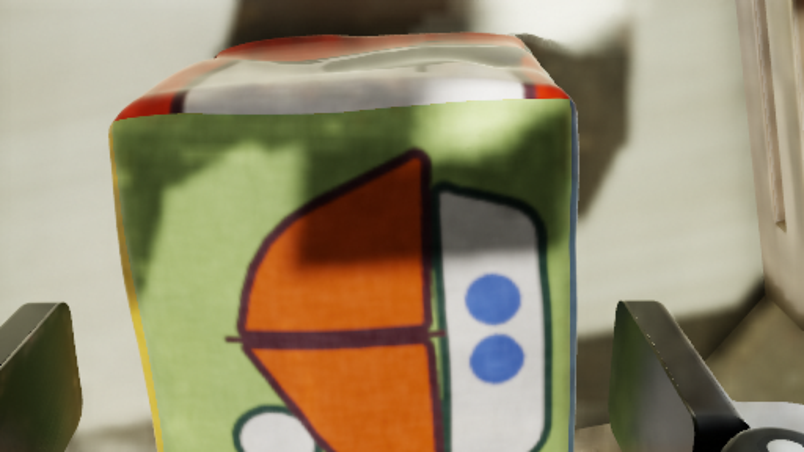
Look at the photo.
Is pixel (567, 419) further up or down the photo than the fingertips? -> Pixel (567, 419) is further down in the photo.
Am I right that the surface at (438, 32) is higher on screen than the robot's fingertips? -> Yes.
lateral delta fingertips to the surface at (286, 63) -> About 15 millimetres to the left.
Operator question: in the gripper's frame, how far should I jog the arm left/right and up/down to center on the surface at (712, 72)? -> It's 84 millimetres to the right and 32 millimetres up.
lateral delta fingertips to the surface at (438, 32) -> About 18 millimetres to the right.
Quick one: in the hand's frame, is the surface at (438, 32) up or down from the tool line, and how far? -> Offset is 42 millimetres up.
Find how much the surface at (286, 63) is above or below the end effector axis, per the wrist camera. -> Roughly 39 millimetres up.
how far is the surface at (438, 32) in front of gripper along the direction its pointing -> About 74 millimetres along the axis.
